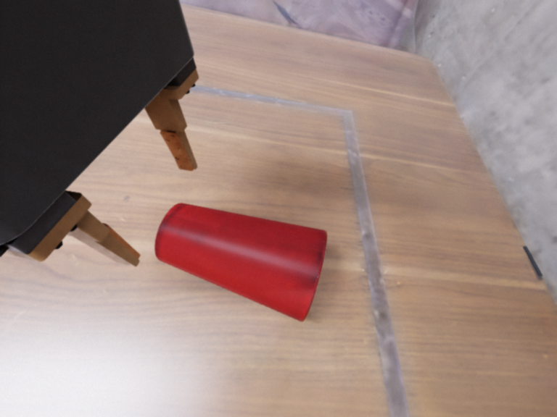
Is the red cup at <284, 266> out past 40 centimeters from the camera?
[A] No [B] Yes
A
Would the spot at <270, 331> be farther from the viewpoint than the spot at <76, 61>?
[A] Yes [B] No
A
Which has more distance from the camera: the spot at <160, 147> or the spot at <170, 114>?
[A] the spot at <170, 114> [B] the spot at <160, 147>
B
